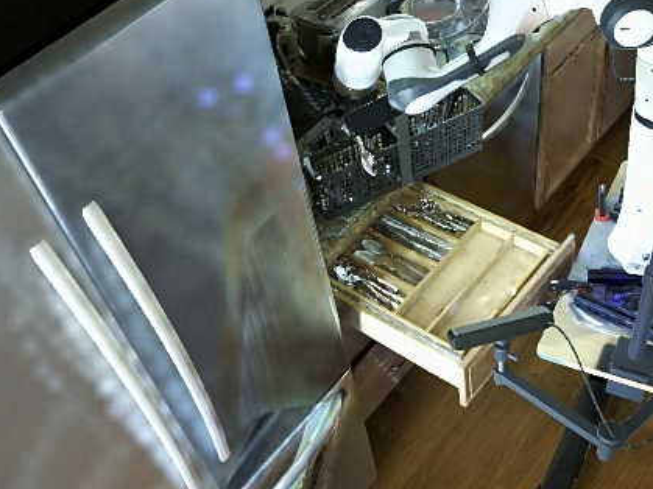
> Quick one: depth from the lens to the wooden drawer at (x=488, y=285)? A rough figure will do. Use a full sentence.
The camera is separated from the wooden drawer at (x=488, y=285) by 193 centimeters.
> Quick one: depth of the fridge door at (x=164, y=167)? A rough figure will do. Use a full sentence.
The camera is separated from the fridge door at (x=164, y=167) by 121 centimeters.
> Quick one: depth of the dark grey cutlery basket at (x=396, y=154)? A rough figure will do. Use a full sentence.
The camera is separated from the dark grey cutlery basket at (x=396, y=154) by 196 centimeters.
